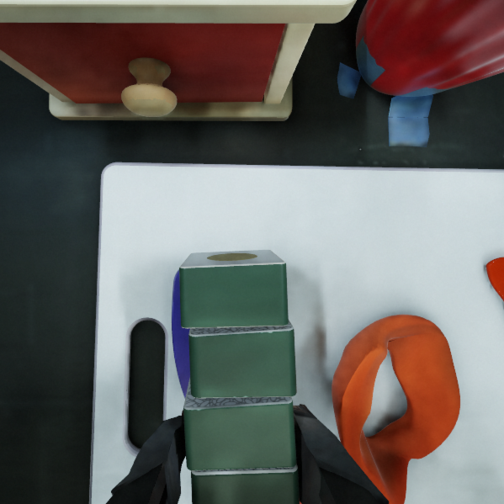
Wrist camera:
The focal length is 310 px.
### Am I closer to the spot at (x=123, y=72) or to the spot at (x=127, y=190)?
the spot at (x=127, y=190)

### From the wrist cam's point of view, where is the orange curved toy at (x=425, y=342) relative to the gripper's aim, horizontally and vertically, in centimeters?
right: 10.9cm, then up: 0.2cm

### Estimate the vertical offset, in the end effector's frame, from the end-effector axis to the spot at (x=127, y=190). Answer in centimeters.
up: 8.6cm

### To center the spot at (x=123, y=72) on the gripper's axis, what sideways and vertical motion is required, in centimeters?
left: 5.4cm, then up: 14.6cm

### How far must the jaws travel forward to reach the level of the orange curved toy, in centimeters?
4.9cm

